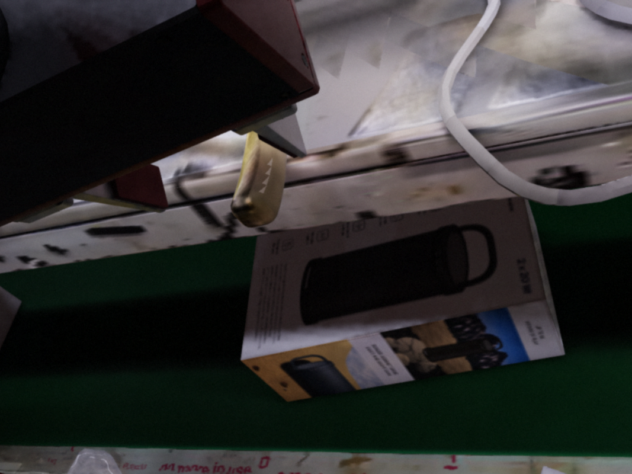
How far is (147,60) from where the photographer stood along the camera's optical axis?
17.0cm

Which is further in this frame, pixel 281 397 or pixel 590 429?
pixel 281 397

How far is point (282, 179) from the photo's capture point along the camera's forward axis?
35.6 centimetres

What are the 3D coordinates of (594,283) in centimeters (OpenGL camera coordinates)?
(33.3, -5.6, -76.1)

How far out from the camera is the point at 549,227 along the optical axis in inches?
32.88

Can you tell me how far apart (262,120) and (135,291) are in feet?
3.114

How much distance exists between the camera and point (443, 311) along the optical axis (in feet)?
2.227

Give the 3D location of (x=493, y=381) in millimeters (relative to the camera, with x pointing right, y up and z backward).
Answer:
(206, -169, -743)

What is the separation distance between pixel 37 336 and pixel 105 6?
1.134 meters

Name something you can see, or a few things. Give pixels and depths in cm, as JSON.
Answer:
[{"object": "glossy curved bar", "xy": [260, 182], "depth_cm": 34.1}, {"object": "white cord", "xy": [506, 178], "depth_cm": 31.1}]

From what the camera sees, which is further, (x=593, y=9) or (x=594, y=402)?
(x=594, y=402)

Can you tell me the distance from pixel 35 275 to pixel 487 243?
96.2 cm

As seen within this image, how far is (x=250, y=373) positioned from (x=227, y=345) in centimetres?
7.2

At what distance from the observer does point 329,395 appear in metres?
0.829

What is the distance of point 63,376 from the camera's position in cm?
107.8

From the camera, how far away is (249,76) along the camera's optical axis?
19.5cm

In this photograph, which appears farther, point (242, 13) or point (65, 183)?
point (65, 183)

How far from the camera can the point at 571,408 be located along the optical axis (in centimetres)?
68.6
